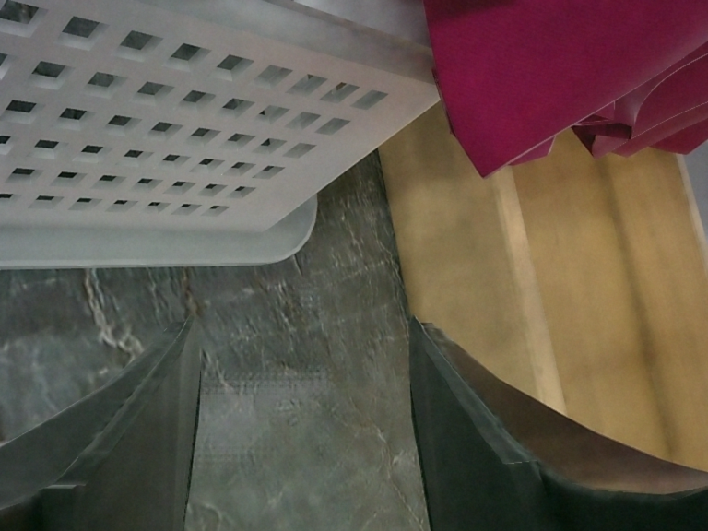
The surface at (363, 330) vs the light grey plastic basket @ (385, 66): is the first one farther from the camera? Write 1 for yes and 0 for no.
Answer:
1
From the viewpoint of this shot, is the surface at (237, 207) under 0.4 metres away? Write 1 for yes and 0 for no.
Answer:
1
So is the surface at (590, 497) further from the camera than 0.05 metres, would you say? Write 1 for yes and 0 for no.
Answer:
1
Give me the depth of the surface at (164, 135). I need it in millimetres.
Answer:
~168 millimetres
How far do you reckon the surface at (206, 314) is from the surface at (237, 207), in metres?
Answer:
~0.037 metres
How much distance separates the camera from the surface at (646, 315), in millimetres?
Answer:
~452 millimetres
